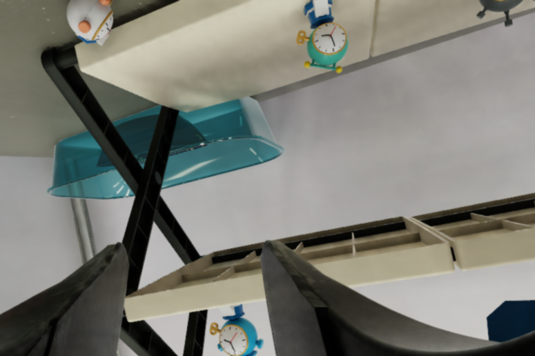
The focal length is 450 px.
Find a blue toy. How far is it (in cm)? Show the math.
Location: (233, 332)
Edge pixels: (218, 343), (252, 323)
Apparent size = sqrt((252 - 218)**2 + (343 - 323)**2) = 39 px
True size ~ 3.0 cm
Depth = focal length * true size / apparent size = 450 * 3.0 / 39 = 34.6 cm
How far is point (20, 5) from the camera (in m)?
0.298
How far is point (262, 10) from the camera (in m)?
0.323
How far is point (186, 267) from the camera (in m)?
0.473
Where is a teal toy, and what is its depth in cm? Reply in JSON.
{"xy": [332, 51], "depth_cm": 31.9}
